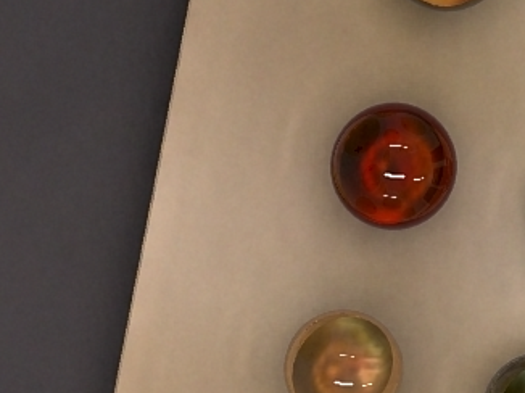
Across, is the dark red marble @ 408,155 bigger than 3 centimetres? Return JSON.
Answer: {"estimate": false}
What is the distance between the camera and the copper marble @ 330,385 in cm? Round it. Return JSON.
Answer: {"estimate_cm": 11}
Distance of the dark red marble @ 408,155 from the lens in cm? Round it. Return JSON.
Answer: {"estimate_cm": 10}
